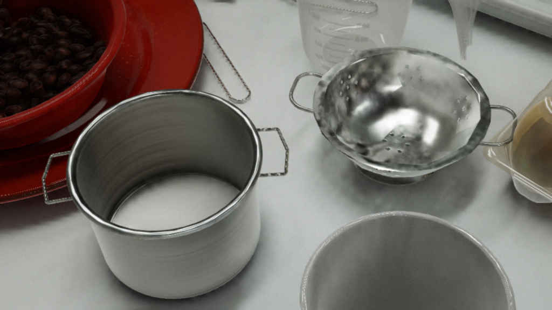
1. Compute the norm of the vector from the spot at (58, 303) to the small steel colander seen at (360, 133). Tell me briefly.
Somewhere around 201 millimetres.
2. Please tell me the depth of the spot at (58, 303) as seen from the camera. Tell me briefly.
391 millimetres.
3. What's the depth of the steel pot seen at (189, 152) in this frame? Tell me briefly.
Roughly 433 millimetres.
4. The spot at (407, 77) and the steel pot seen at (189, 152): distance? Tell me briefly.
Approximately 143 millimetres.
